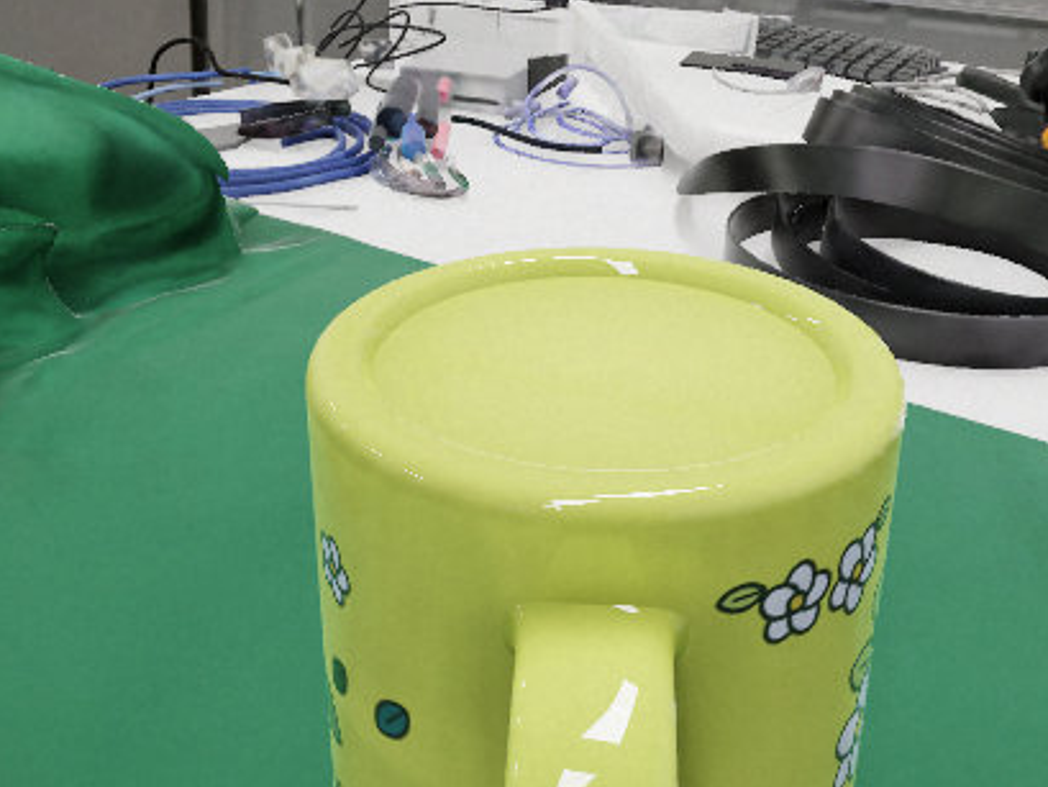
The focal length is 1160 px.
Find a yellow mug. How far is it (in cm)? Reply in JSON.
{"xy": [611, 439], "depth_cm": 14.5}
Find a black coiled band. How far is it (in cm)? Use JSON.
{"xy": [1021, 198], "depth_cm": 52.2}
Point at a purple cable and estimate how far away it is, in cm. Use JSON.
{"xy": [516, 114], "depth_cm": 88.8}
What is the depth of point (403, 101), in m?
0.81
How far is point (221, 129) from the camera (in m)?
0.81
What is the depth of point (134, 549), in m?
0.33
